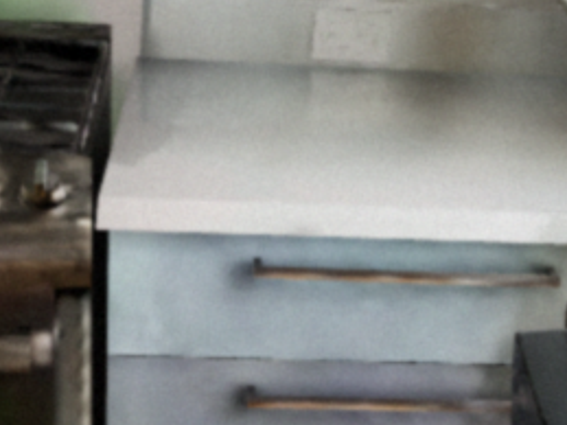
the spot at (257, 309) camera distance: 1.48 m.
the spot at (530, 134) behind the spot at (241, 211) (depth): 0.30 m.
the spot at (257, 309) distance from the spot at (294, 301): 0.04 m.
the spot at (281, 77) depth (from camera): 1.93 m.
